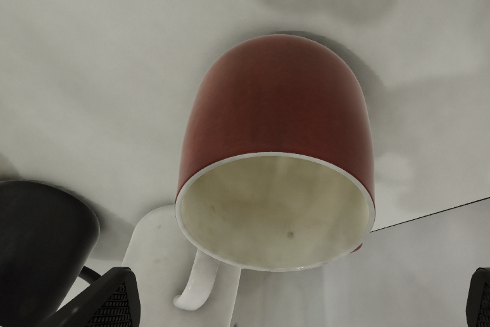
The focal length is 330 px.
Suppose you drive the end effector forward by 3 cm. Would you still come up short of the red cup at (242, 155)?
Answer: no
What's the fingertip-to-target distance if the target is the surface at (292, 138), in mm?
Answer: 49 mm
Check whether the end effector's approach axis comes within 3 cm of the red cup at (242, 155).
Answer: no
